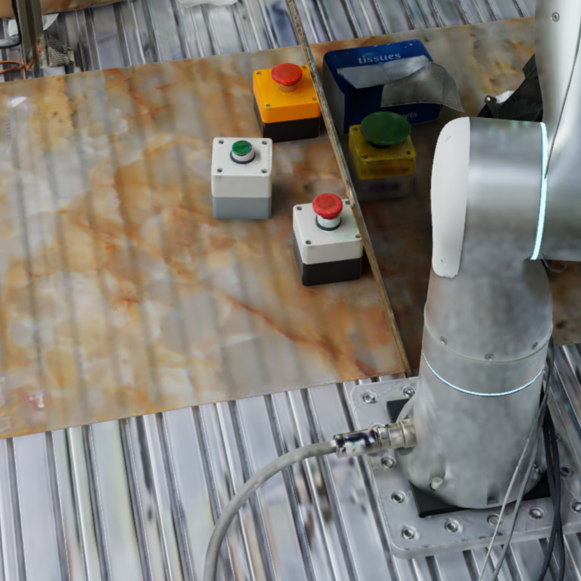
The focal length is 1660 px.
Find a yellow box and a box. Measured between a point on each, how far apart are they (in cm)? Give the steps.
Yellow box: at (379, 139), depth ≈ 199.3 cm
Box: at (237, 195), depth ≈ 198.7 cm
Offset in the image plane ≈ 18.4 cm
Depth offset = 199.3 - 198.7 = 0.6 cm
Distance = sqrt(offset in the image plane^2 + depth offset^2) = sqrt(18.4^2 + 0.6^2) = 18.4 cm
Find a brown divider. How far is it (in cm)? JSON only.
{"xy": [372, 261], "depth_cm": 168.6}
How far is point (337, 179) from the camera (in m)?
2.07
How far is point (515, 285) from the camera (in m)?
1.51
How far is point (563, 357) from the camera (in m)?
1.87
